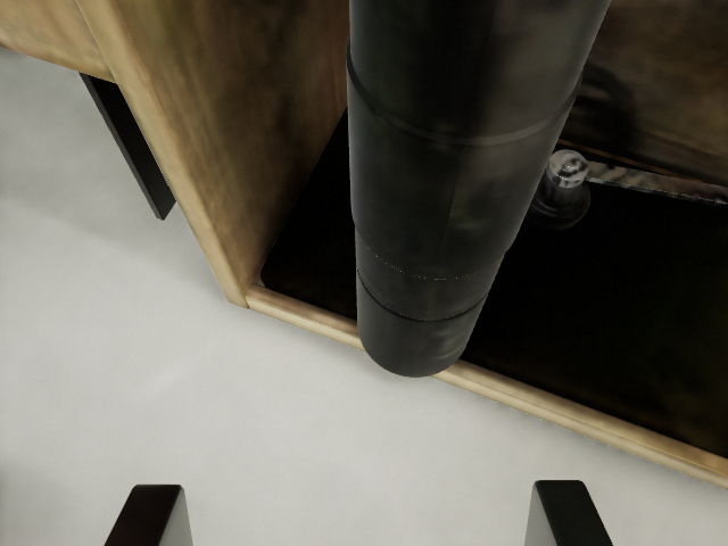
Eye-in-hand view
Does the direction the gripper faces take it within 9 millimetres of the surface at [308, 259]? no
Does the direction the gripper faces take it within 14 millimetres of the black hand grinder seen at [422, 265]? no
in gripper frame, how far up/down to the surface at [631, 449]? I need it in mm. 51 down
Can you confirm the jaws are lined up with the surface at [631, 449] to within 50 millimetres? no
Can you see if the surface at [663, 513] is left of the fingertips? no
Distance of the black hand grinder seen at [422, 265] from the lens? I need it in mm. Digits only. 125
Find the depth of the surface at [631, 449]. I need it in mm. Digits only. 189
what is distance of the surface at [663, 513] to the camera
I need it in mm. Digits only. 186
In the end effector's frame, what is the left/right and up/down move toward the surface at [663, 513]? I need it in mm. 93 to the right / 67 down
